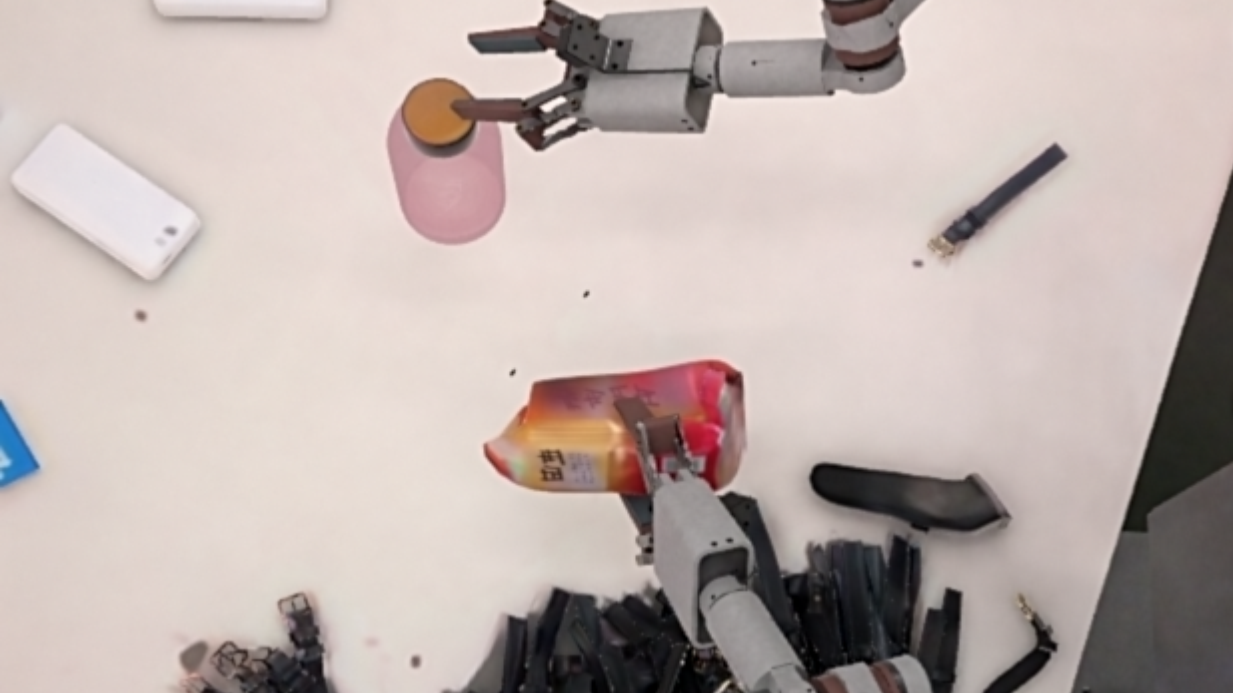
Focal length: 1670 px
(1) What is the distance between the camera and the white power bank located at <150, 244>? (in m) Number only.
Solution: 1.4
(2) Wider than 0.04 metres? I mean the white power bank located at <150, 244>. (yes/no)
Solution: Yes.
(3) How far is the pink bottle located at <468, 178> from where the picture was taken? (in m) Number only.
Solution: 1.4
